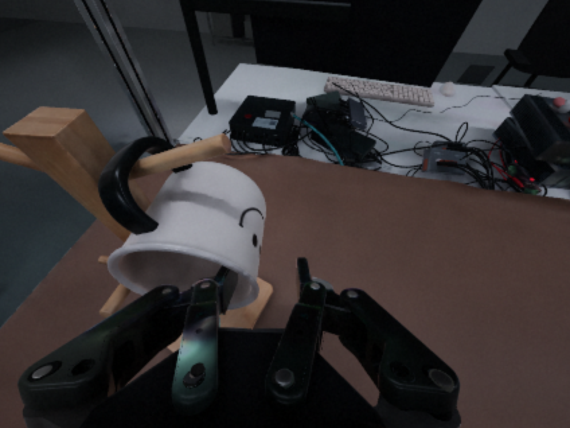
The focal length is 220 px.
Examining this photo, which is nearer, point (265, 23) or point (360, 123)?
point (265, 23)

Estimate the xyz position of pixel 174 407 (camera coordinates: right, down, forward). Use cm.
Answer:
(-3.1, 5.3, 6.0)

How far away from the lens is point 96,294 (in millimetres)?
383

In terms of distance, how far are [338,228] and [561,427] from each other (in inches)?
15.95

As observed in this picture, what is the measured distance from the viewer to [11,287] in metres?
1.102

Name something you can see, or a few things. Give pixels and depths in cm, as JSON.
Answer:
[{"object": "wooden cup rack", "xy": [41, 144], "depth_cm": 10.1}, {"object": "keyboard", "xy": [395, 92], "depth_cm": 89.2}]

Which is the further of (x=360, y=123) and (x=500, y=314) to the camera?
(x=360, y=123)

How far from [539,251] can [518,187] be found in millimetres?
200

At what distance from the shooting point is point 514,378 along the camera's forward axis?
32.9cm

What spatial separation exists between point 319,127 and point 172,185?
0.638m

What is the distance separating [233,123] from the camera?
66.0 cm

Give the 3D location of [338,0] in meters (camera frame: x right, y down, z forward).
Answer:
(0.126, -0.514, 0.528)

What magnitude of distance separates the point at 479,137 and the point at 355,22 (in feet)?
1.836

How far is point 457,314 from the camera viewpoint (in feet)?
1.252

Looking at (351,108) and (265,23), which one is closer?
(265,23)

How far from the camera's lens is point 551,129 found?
1.817 ft

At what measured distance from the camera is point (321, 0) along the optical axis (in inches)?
21.09

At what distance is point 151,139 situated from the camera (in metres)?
0.131
